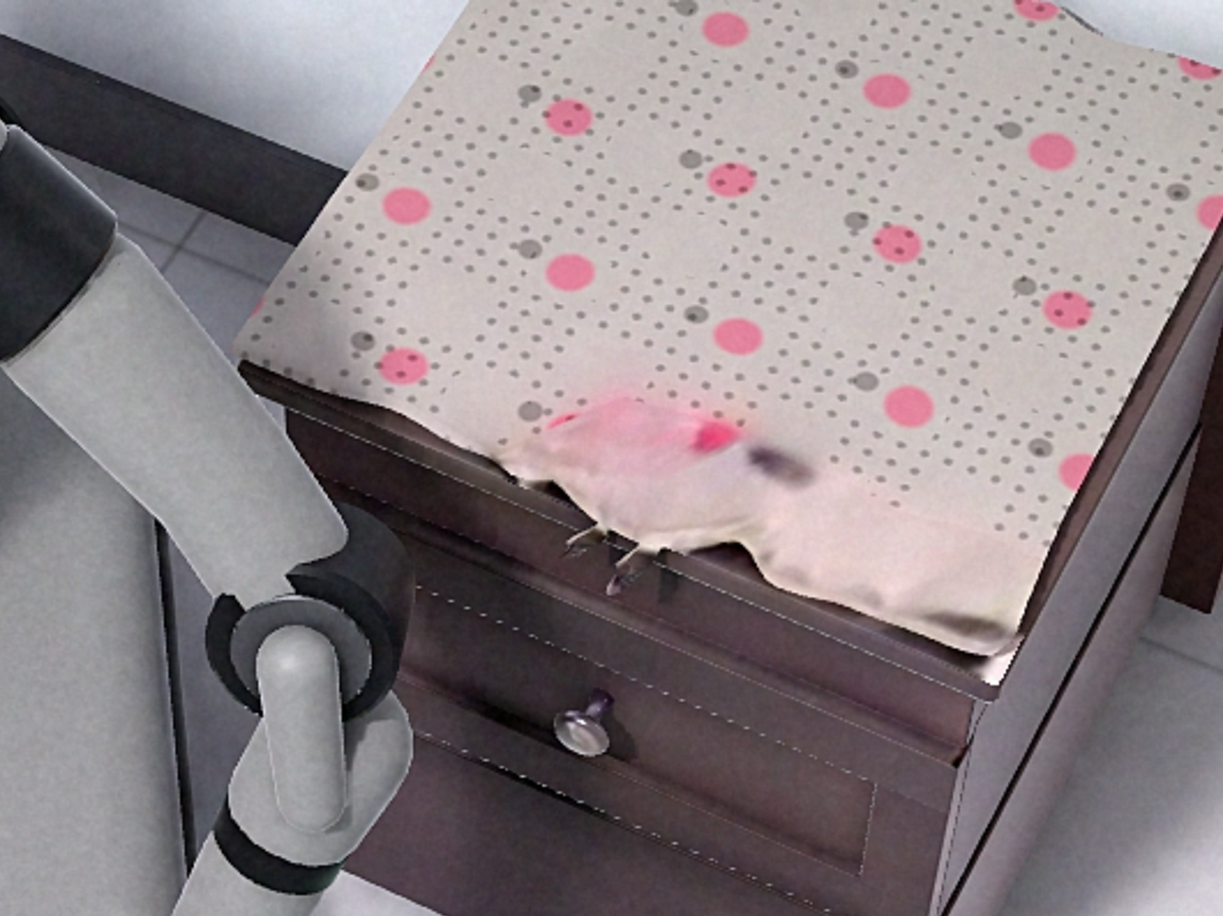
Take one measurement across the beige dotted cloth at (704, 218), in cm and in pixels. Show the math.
Actual span ≈ 39.5 cm
Endpoints: (420, 76), (1112, 423)
Span in the image = √((1112 - 420)² + (423 - 76)²) = 774 px
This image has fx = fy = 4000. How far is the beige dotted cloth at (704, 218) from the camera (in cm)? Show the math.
Distance = focal length × actual span / span in the image = 4000 × 39.5 / 774 = 204.1 cm
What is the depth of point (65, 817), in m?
2.067
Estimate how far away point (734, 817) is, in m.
2.044
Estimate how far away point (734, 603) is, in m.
1.906
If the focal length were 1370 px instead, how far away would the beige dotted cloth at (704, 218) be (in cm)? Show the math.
Distance = focal length × actual span / span in the image = 1370 × 39.5 / 774 = 69.9 cm
